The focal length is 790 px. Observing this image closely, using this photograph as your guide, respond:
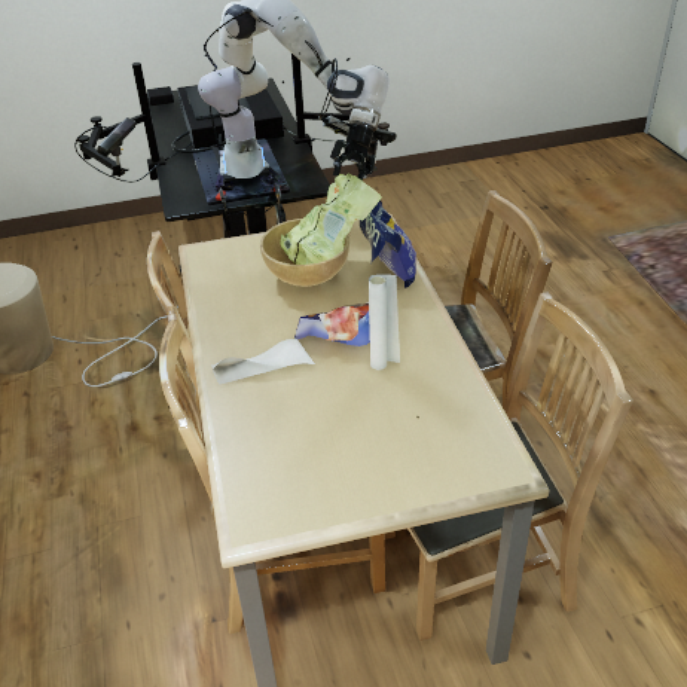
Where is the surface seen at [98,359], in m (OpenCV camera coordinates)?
(-1.063, 0.067, 3.430)

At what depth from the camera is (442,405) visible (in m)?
2.027

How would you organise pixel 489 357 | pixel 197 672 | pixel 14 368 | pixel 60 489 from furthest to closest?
pixel 14 368, pixel 60 489, pixel 489 357, pixel 197 672

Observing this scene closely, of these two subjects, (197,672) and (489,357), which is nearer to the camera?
(197,672)

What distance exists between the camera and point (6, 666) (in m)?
2.351

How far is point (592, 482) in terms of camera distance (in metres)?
2.043

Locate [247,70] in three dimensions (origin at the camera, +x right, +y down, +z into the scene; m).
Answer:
(-0.325, -0.925, 2.660)

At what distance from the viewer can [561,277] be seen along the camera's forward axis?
3.802 m

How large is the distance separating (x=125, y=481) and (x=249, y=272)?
0.953 meters

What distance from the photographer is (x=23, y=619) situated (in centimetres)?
247.0

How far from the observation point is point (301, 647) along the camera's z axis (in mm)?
2368

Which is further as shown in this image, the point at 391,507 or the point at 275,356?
the point at 275,356

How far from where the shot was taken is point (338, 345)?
2.229 m

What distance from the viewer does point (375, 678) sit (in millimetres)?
2286

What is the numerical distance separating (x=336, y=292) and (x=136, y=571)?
112.9 cm

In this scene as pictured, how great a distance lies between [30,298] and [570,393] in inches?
86.61

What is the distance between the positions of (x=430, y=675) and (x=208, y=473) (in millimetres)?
921
